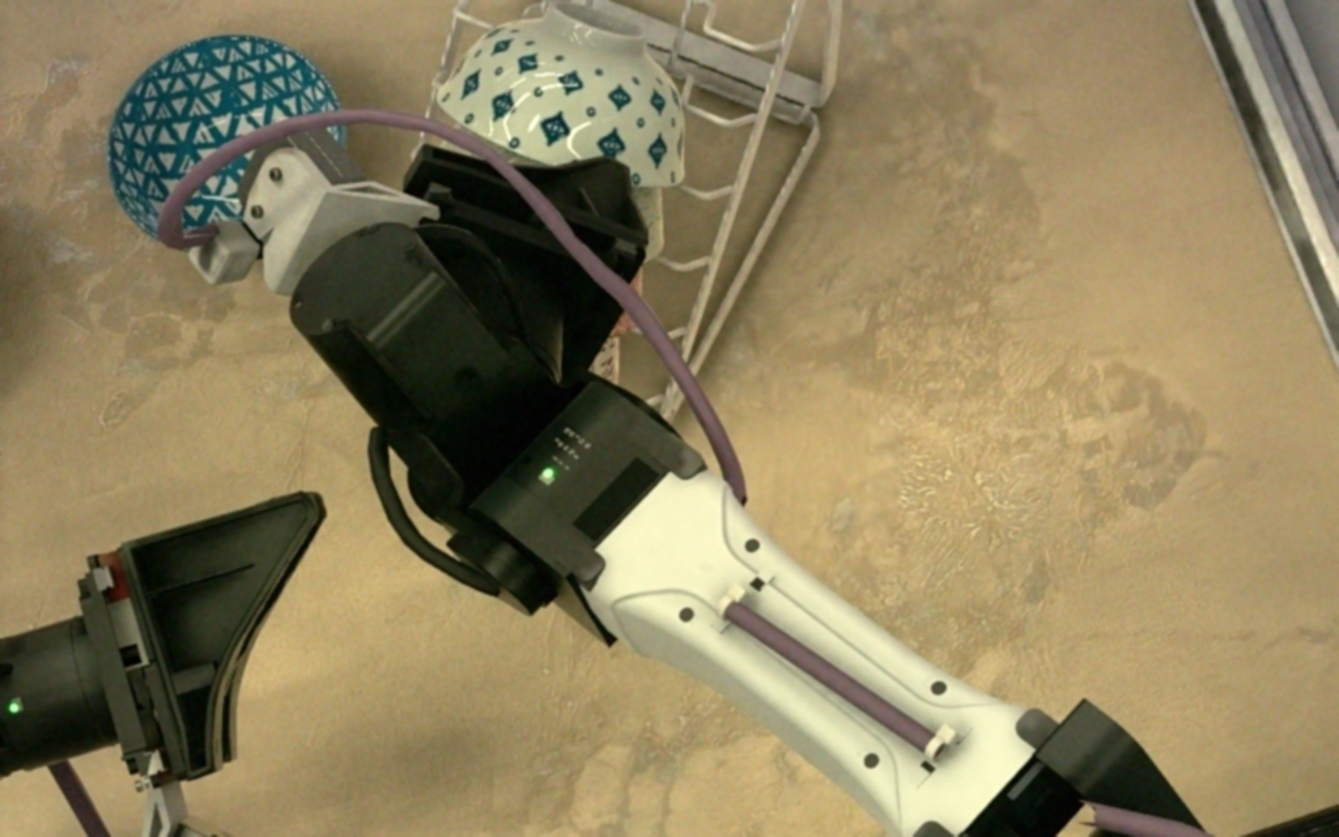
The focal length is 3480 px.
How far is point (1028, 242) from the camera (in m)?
1.71
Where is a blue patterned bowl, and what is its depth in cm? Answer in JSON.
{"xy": [511, 81], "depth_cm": 154.5}
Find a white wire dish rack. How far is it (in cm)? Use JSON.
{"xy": [663, 34], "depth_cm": 173.7}
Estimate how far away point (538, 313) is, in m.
1.37
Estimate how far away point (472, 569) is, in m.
1.27
